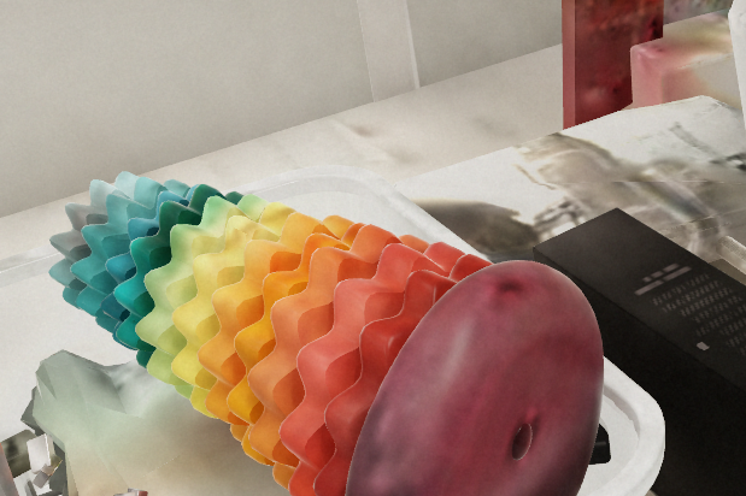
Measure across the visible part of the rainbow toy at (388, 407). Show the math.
Real span ~ 24.1 cm
Opposite edges: (117, 342), (591, 456)
Span in pixels = sqrt((591 - 117)**2 + (456 - 342)**2) = 488 px
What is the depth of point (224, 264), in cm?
75.9
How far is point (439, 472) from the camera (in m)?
0.670
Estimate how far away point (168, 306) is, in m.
0.771
